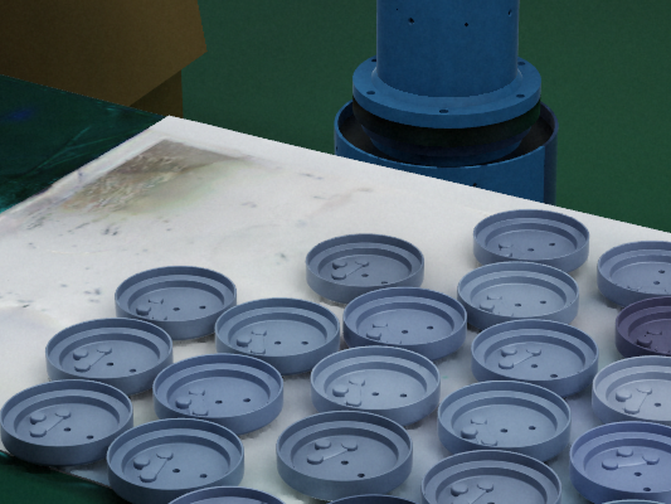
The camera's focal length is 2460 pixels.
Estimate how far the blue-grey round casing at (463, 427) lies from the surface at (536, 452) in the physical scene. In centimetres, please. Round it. distance from the surface at (536, 452) to the blue-grey round casing at (463, 427) is roughly 4 centimeters
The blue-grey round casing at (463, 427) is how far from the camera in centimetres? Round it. From where the picture was taken, the blue-grey round casing at (463, 427) is about 118 centimeters away.
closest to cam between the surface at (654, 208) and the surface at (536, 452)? Depth-wise, of the surface at (654, 208) and the surface at (536, 452), the nearer is the surface at (536, 452).
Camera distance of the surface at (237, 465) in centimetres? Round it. In this image, the depth of the surface at (237, 465) is roughly 114 centimeters.
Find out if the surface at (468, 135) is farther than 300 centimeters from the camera no
